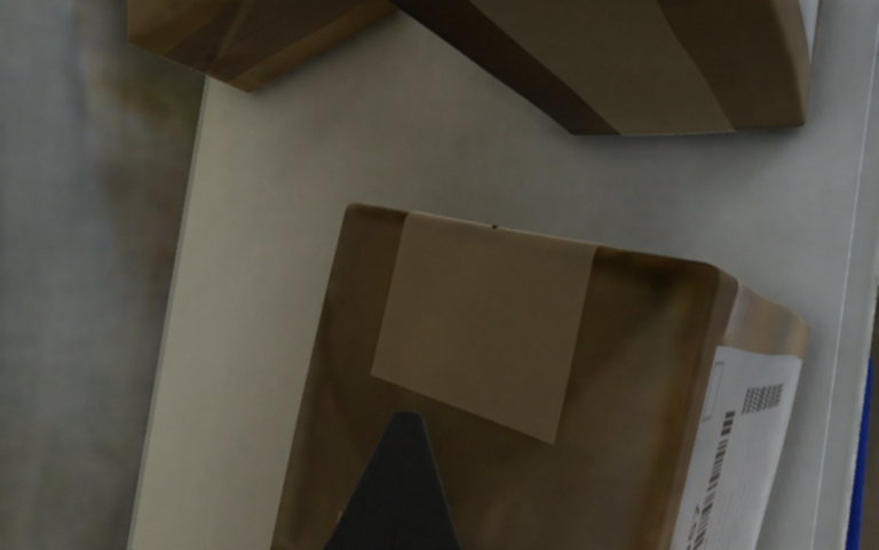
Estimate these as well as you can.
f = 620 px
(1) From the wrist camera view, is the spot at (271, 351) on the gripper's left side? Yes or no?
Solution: Yes
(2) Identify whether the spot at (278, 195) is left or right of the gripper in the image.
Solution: I'd say left.
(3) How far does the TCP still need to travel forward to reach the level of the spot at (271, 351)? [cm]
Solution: Close to 20 cm.
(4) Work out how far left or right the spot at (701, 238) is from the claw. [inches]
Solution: 4 in to the right to line up with the spot at (701, 238).
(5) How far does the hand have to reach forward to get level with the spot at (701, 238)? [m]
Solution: 0.13 m ahead.
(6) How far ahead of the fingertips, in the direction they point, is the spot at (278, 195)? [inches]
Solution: I'd say 10 in.
